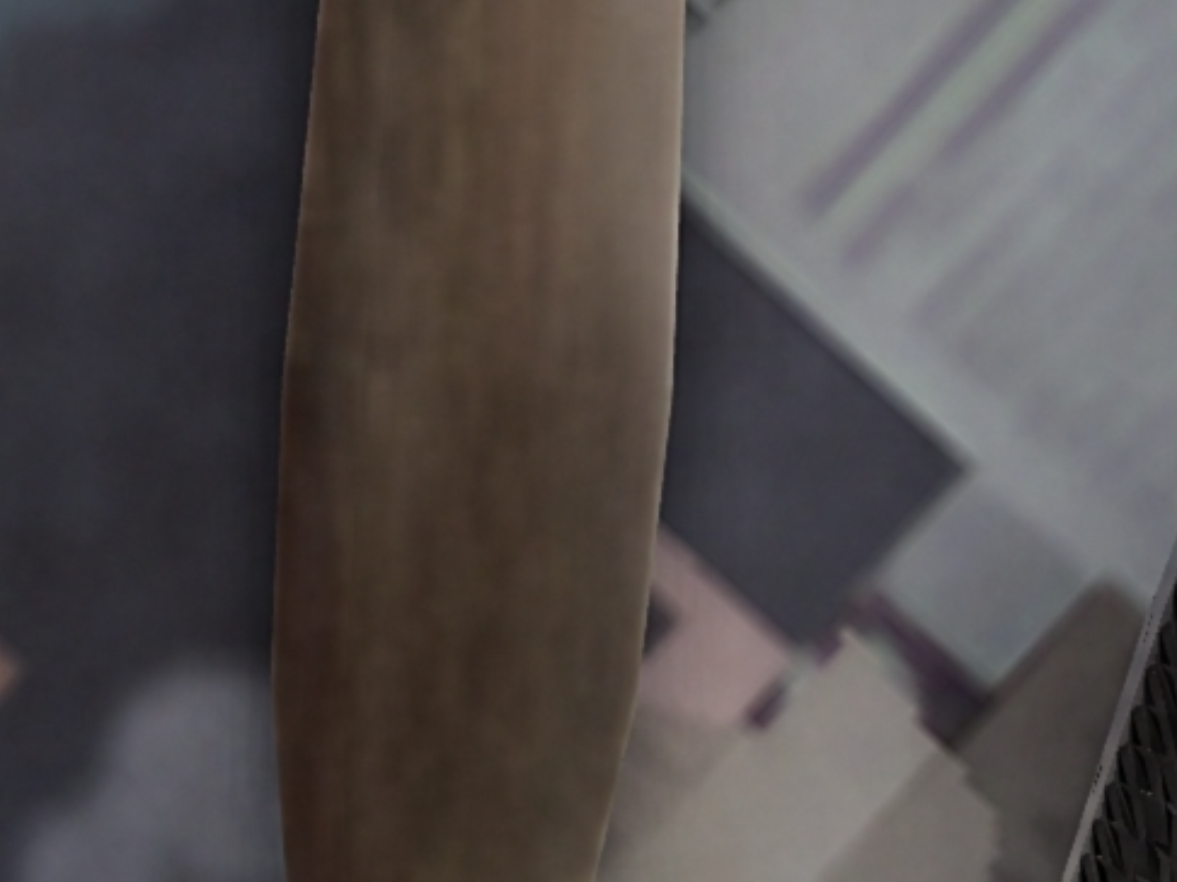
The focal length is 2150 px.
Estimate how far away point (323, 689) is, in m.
0.14
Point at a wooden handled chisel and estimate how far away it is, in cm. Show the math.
Position in the image: (444, 863)
Edges: (278, 470), (660, 489)
Span in pixels = √((660 - 278)² + (489 - 470)²) = 382 px
Actual span ≈ 2.5 cm
Depth = focal length × actual span / span in pixels = 2150 × 2.5 / 382 = 14.1 cm
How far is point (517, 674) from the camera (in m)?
0.13
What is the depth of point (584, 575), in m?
0.13
